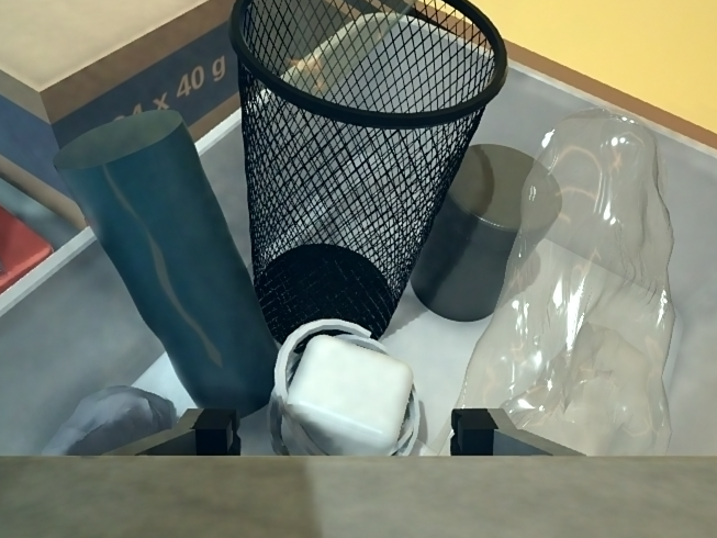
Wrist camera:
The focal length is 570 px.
At what distance from the camera does the white charger at (x=363, y=405) appear?
A) 17.6 centimetres
B) 11.9 centimetres
A) 17.6 centimetres
Of the spot at pixel (x=393, y=471) and the spot at pixel (x=514, y=167), which one is farther from the camera?
A) the spot at pixel (x=514, y=167)
B) the spot at pixel (x=393, y=471)
A) the spot at pixel (x=514, y=167)
nearer the camera? the spot at pixel (x=271, y=436) or the spot at pixel (x=182, y=31)
A) the spot at pixel (x=271, y=436)
B) the spot at pixel (x=182, y=31)
A) the spot at pixel (x=271, y=436)
Do you think the spot at pixel (x=287, y=430) or the spot at pixel (x=96, y=186) is closer to the camera?
A) the spot at pixel (x=96, y=186)
B) the spot at pixel (x=287, y=430)
A) the spot at pixel (x=96, y=186)
distance from camera to the spot at pixel (x=194, y=230)?
A) 8.4 centimetres
B) 33.5 centimetres
C) 66.7 centimetres
D) 16.8 centimetres
D) 16.8 centimetres
Estimate how far the white charger at (x=363, y=405) lies from the spot at pixel (x=393, y=471) in the physical scene.
A) 3.6 centimetres
B) 1.9 centimetres
C) 6.8 centimetres
D) 13.1 centimetres
C) 6.8 centimetres
